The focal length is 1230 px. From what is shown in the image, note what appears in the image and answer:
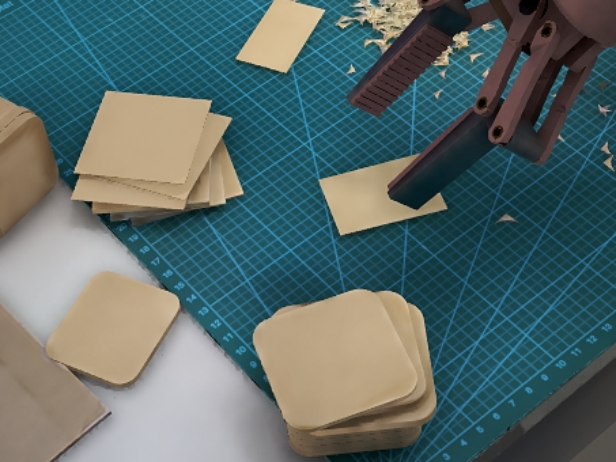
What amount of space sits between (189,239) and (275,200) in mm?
49

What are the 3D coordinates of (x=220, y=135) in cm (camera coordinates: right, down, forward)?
(-4.6, -5.0, 64.8)

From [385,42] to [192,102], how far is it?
0.120 meters

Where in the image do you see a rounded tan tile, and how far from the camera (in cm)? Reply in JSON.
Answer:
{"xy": [106, 343], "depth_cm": 58.6}

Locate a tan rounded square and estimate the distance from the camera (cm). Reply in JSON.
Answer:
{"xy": [325, 363], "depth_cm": 52.7}

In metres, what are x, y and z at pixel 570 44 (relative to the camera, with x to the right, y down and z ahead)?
(0.112, -0.079, 0.524)

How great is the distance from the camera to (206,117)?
2.148ft

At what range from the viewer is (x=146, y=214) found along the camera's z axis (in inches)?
24.80

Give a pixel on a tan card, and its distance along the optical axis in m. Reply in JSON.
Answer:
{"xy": [146, 140], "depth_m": 0.647}

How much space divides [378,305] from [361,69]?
191 mm

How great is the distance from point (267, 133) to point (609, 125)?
7.17 inches

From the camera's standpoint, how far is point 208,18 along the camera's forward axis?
0.726 meters

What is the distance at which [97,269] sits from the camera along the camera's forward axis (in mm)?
619

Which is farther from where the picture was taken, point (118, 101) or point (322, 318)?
point (118, 101)

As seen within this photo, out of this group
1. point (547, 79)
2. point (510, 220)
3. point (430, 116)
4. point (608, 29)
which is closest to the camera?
point (608, 29)

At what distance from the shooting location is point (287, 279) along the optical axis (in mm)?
603

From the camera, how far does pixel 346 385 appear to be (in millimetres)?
520

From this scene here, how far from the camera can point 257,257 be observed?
61.3 centimetres

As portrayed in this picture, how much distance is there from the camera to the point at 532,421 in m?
0.561

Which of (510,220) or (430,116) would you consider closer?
(510,220)
